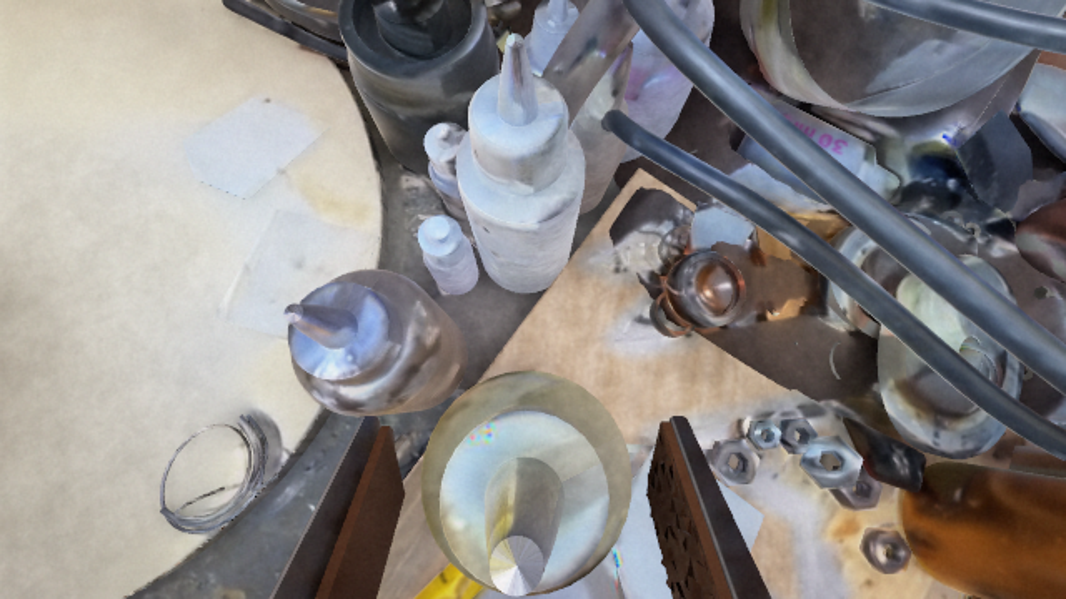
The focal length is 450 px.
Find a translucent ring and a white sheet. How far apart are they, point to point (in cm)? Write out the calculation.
Translucent ring: at (996, 60), depth ≈ 18.1 cm
White sheet: at (249, 147), depth ≈ 24.0 cm
Offset in the image plane ≈ 33.6 cm
Depth offset = 24.0 - 18.1 = 5.9 cm
Distance = √(offset in the image plane² + depth offset²) = √(33.6² + 5.9²) = 34.1 cm
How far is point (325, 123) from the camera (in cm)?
24.5
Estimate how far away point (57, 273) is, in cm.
22.1
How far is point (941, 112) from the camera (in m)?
0.20
